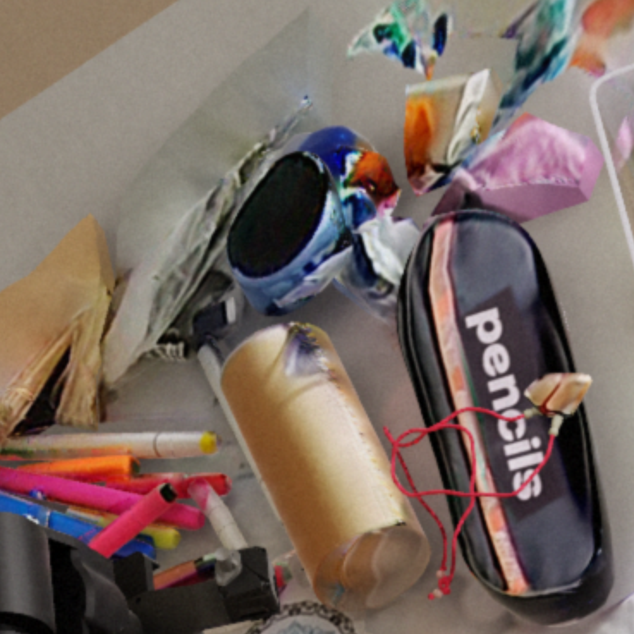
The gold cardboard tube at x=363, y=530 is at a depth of 1.85 metres.
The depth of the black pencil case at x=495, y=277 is 1.92 metres.
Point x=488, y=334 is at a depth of 1.90 metres.
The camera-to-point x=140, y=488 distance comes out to 1.98 metres.
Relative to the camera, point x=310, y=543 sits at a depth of 1.86 metres.
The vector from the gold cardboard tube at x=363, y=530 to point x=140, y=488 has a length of 0.19 metres.
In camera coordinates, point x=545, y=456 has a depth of 1.85 metres.
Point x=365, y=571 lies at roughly 1.89 metres from the camera.
